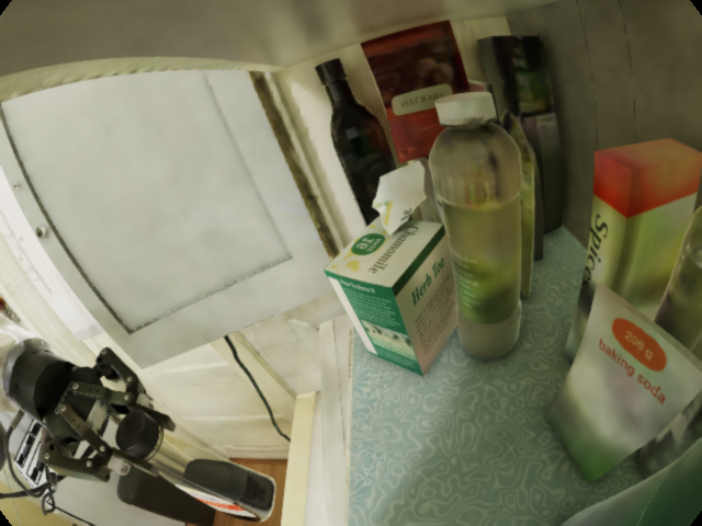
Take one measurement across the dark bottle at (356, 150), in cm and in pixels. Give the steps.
True size ≈ 5.7 cm
Edge pixels: (338, 158), (387, 139)
Apparent size = √((387 - 338)² + (158 - 139)²) = 53 px
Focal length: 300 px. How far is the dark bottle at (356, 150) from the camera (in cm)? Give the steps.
Depth = focal length × true size / apparent size = 300 × 5.7 / 53 = 32.3 cm
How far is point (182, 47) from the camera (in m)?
0.091
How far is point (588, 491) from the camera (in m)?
0.108
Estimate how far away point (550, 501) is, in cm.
11.8
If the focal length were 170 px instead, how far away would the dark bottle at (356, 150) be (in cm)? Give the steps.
Depth = focal length × true size / apparent size = 170 × 5.7 / 53 = 18.3 cm
